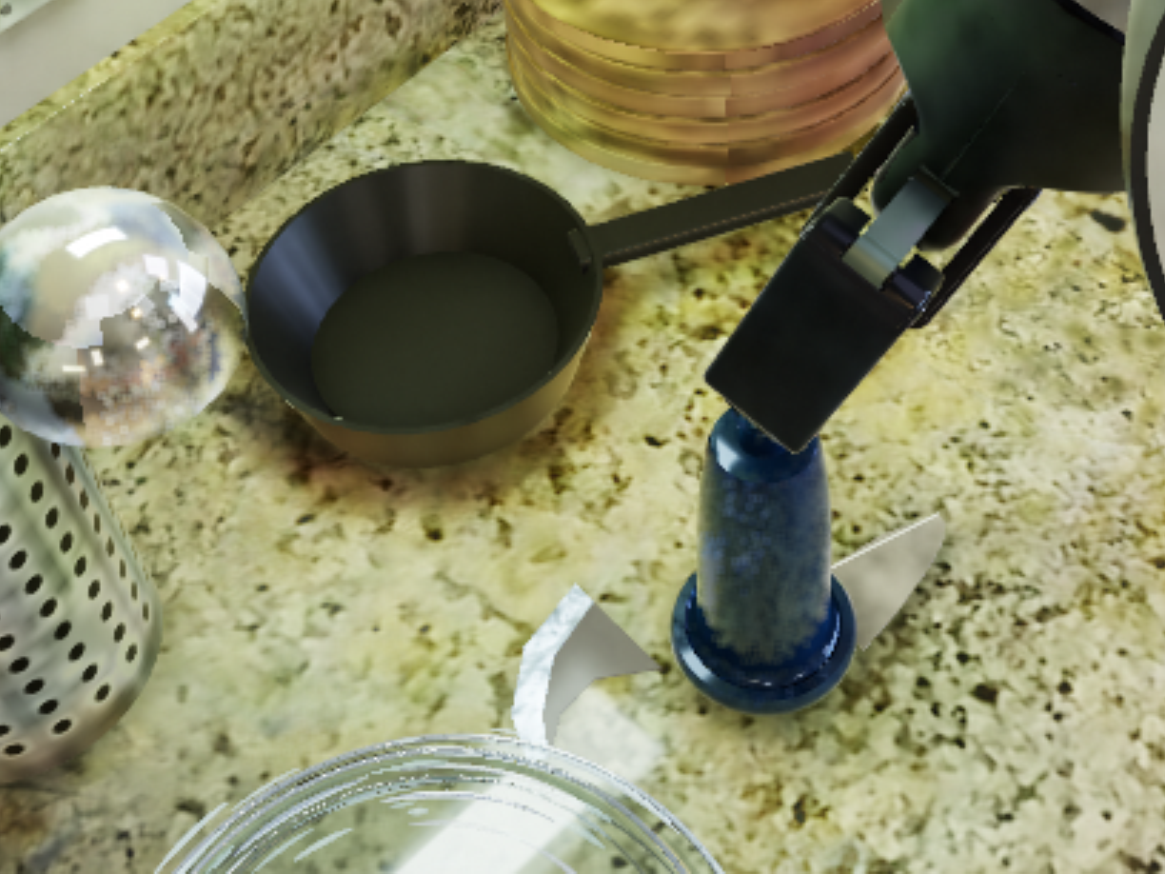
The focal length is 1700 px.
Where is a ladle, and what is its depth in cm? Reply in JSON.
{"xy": [112, 329], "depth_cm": 42.7}
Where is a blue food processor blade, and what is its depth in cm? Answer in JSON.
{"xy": [792, 601], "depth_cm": 54.3}
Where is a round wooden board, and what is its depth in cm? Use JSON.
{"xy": [675, 107], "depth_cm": 72.3}
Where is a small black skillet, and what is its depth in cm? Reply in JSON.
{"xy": [378, 315], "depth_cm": 71.4}
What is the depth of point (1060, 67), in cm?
30.0
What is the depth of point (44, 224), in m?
0.435
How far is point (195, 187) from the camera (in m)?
0.738
